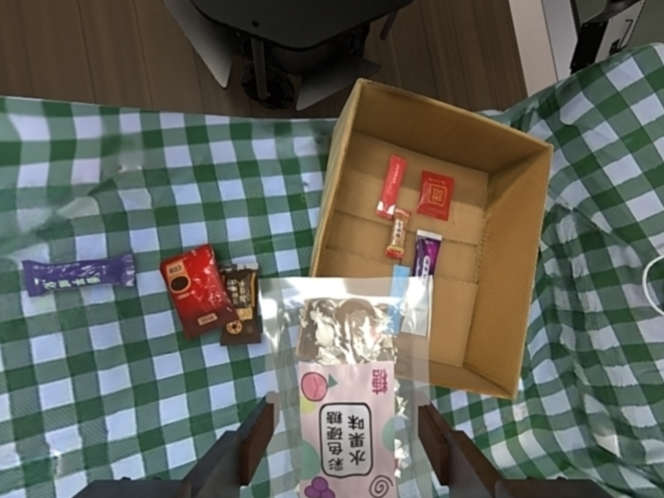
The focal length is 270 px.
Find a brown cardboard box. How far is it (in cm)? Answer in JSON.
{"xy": [490, 171], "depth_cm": 43.3}
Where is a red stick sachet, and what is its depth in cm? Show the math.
Location: (396, 165)
Endpoints: (383, 216), (399, 157)
Apparent span = √((399 - 383)² + (216 - 157)²) = 61 px
Actual span ≈ 9.6 cm
Depth = focal length · actual span / apparent span = 270 · 9.6 / 61 = 42.5 cm
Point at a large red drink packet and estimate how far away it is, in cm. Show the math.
Location: (193, 274)
Endpoints: (183, 253), (213, 329)
Apparent span = √((213 - 183)² + (329 - 253)²) = 82 px
Actual span ≈ 10.6 cm
Depth = focal length · actual span / apparent span = 270 · 10.6 / 82 = 34.9 cm
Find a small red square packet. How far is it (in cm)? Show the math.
Location: (433, 201)
Endpoints: (431, 216), (438, 174)
Apparent span = √((438 - 431)² + (216 - 174)²) = 43 px
Actual span ≈ 6.9 cm
Depth = focal length · actual span / apparent span = 270 · 6.9 / 43 = 43.3 cm
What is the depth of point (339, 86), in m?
0.688
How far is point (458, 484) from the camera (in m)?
0.091
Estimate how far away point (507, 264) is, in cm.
36.6
